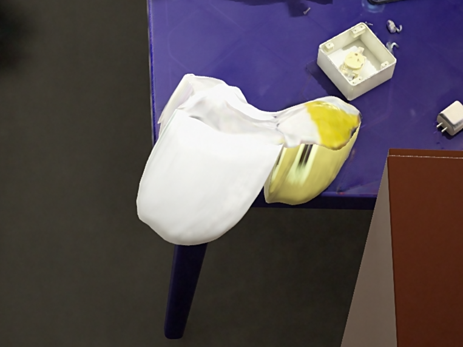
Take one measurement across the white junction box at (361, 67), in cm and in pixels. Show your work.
Physical span: about 11.3 cm
Edge pixels: (335, 36), (376, 85)
Span in the image = sqrt((376 - 335)^2 + (85 - 36)^2) = 64 px
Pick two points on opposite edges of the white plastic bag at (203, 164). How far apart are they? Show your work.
Physical span: about 19.0 cm
Edge pixels: (157, 141), (259, 192)
Span in the image = sqrt((259 - 157)^2 + (192 - 141)^2) = 114 px
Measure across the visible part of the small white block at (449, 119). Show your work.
Physical span: about 5.1 cm
Edge pixels: (449, 105), (449, 134)
Span in the image = 134 - 105 = 29 px
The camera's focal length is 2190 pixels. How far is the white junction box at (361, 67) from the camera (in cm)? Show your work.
Distance = focal length * physical span / span in the image = 2190 * 11.3 / 64 = 386.7 cm
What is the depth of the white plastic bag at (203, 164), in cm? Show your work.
Distance = focal length * physical span / span in the image = 2190 * 19.0 / 114 = 365.0 cm
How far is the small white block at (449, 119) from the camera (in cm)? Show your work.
Distance = focal length * physical span / span in the image = 2190 * 5.1 / 29 = 385.1 cm
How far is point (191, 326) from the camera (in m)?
4.31
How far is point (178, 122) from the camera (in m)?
3.65
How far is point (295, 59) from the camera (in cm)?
390.6
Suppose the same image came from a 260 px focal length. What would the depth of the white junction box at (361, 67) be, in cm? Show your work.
Distance = focal length * physical span / span in the image = 260 * 11.3 / 64 = 45.9 cm
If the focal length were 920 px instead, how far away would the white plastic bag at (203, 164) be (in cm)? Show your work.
Distance = focal length * physical span / span in the image = 920 * 19.0 / 114 = 153.3 cm
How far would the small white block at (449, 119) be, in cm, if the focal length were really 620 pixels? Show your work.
Distance = focal length * physical span / span in the image = 620 * 5.1 / 29 = 109.0 cm
